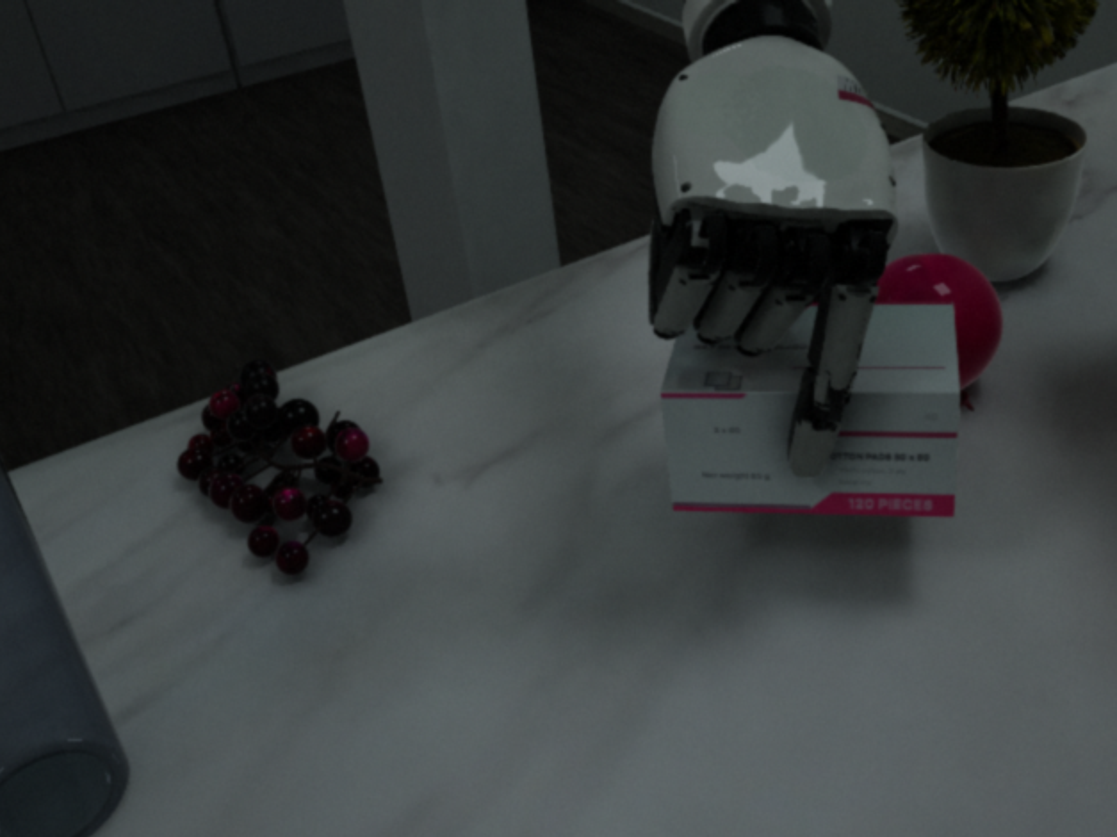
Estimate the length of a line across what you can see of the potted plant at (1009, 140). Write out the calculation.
Physical span ≈ 9.7 cm
Opposite edges: (922, 140), (1088, 140)
Apparent span = 1088 - 922 = 166 px
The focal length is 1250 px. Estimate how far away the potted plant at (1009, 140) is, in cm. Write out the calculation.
Distance = focal length * physical span / apparent span = 1250 * 9.7 / 166 = 73.0 cm
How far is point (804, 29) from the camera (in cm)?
49.9
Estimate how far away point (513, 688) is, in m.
0.54
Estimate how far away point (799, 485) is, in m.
0.54
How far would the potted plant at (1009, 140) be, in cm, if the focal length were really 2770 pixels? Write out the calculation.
Distance = focal length * physical span / apparent span = 2770 * 9.7 / 166 = 161.9 cm
